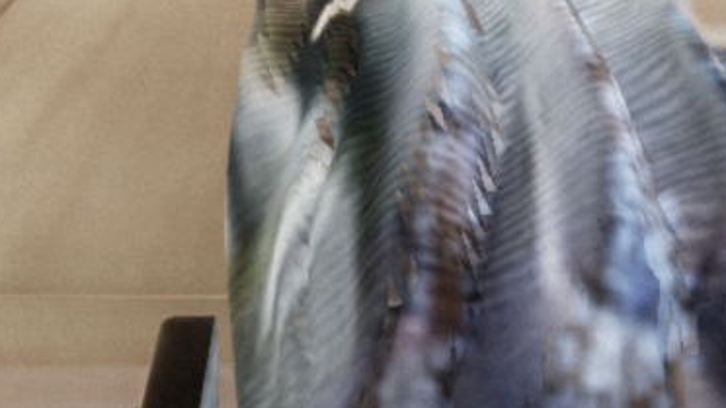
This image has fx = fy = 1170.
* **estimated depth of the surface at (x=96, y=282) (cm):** 33.0
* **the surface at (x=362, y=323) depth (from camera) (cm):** 17.5
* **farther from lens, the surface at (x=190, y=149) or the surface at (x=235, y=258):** surface at (x=190, y=149)
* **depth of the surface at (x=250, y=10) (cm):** 57.8
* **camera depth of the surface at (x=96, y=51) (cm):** 51.4
